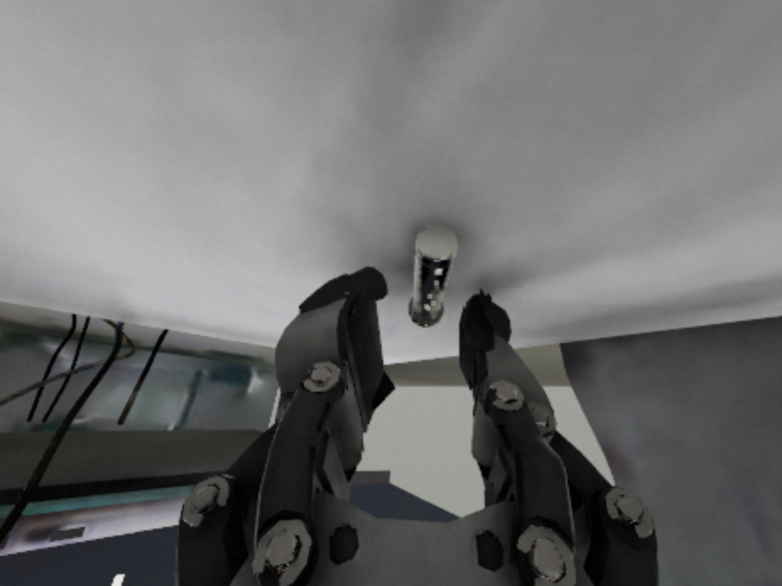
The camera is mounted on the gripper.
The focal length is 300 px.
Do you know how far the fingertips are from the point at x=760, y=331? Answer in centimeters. About 15.8 centimeters.
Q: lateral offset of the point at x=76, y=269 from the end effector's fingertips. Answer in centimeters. Left 17.8 centimeters.
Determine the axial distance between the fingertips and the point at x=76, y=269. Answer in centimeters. About 2.5 centimeters.
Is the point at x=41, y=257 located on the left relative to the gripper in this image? Yes.
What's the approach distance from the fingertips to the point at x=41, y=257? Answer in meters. About 0.019 meters.
